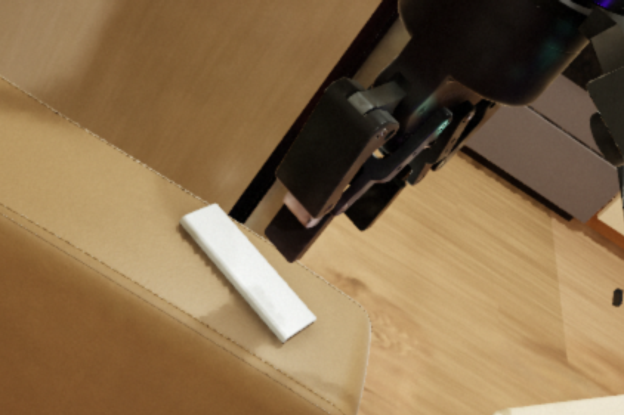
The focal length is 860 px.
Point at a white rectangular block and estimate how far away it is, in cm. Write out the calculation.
Position in the image: (234, 251)
Edge pixels: (196, 211), (300, 332)
Apparent size = sqrt((300 - 196)^2 + (332 - 211)^2) = 160 px
Actual size: about 9.2 cm
Distance from the camera = focal length * actual size / apparent size = 860 * 9.2 / 160 = 49.4 cm
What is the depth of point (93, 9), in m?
0.938
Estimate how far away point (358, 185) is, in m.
0.379
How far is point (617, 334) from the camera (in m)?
2.196
